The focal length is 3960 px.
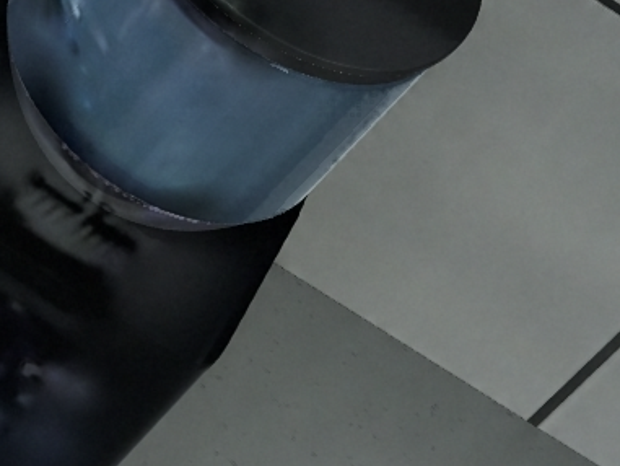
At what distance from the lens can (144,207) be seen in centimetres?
116.6

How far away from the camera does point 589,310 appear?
1.543 metres

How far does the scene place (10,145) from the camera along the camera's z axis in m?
1.174

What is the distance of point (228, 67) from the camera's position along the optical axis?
111.5 centimetres

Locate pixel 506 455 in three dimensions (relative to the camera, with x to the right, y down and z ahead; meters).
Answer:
(0.078, 0.089, 1.576)

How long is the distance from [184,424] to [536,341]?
0.506 feet

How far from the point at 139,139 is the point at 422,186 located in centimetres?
38.9

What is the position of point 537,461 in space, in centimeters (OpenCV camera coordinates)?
(9.1, 9.2, 158.3)

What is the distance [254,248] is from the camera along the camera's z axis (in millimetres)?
1191

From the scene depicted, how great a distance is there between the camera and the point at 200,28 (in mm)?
1109

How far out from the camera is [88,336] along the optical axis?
118.6 centimetres

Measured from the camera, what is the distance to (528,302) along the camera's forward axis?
1548mm
